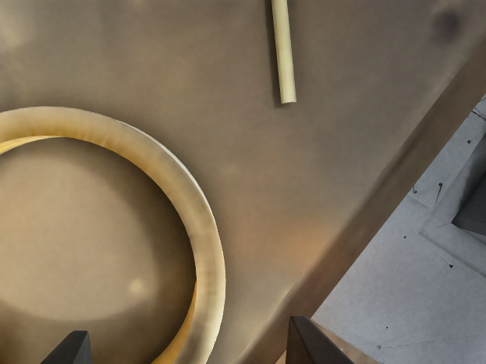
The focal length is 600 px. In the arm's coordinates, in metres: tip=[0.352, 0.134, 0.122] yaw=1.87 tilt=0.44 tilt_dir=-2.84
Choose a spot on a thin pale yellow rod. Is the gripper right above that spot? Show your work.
Thin pale yellow rod: at (289, 78)
Going straight down, the gripper lands at: (191, 278)
Gap right in the picture ≈ 0.027 m
Gap up in the picture ≈ 0.056 m
Picture right, in the arm's axes = (cos(yaw), sin(yaw)) = (cos(1.87), sin(1.87)) = (-0.295, 0.956)
Picture up, in the arm's axes = (-sin(yaw), cos(yaw)) = (-0.956, -0.295)
Move = gap right × picture right + gap up × picture up = 0.027 × (-0.295, 0.956) + 0.056 × (-0.956, -0.295) = (-0.062, 0.009) m
Target = tip + move = (0.352, 0.134) + (-0.062, 0.009) = (0.290, 0.143) m
Length of the move = √((-0.062)² + 0.009²) = 0.063 m
Lined up (within 0.02 m)? 0.063 ≥ 0.02, so no
